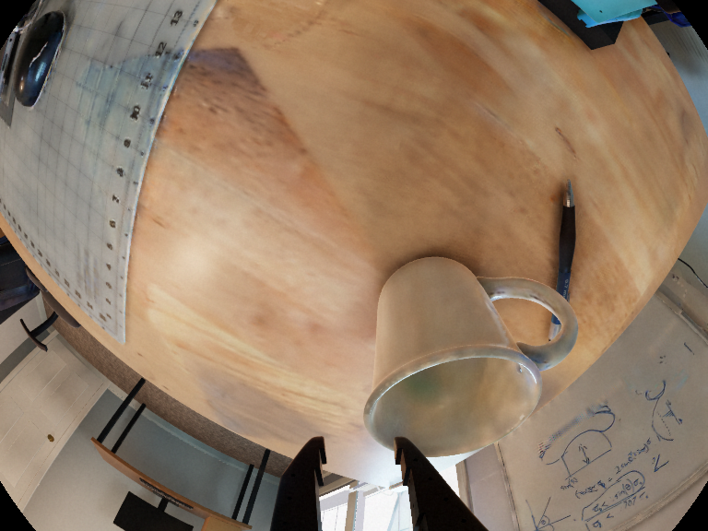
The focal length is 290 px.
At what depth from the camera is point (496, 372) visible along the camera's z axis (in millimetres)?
137

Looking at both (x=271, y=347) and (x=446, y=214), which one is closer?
(x=446, y=214)

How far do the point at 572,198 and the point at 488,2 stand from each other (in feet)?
0.439

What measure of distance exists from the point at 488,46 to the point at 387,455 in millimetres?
401

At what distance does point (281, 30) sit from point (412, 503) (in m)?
0.233

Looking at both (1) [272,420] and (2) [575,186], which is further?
(1) [272,420]

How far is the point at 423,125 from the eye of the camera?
0.145 m

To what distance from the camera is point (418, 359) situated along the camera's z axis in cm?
9.6

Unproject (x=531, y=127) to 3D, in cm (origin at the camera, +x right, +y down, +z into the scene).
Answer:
(10.8, -8.4, 13.6)

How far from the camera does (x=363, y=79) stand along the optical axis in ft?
0.448

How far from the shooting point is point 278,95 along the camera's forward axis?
143 millimetres

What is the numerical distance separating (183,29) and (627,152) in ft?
1.056

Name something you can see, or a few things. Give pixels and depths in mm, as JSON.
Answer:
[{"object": "mug", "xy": [448, 322], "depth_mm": 111}, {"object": "mechanical pencil", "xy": [564, 273], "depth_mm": 163}]

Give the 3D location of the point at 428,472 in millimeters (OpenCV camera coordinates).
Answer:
(25, 69, 76)

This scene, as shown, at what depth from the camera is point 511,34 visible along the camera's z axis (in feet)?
0.368

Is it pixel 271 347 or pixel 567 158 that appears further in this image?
pixel 271 347

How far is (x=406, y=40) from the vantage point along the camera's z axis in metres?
0.124

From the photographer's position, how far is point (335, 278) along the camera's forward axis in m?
0.192
